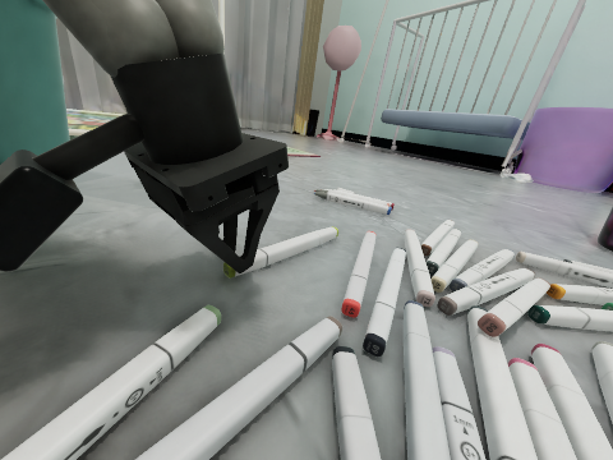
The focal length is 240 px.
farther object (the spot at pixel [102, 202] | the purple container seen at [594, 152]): The purple container seen at [594, 152].
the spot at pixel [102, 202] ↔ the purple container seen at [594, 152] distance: 163.7 cm.
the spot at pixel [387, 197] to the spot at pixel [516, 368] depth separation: 39.7 cm.
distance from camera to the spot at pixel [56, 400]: 10.5 cm.
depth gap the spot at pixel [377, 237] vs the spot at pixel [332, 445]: 22.4 cm.
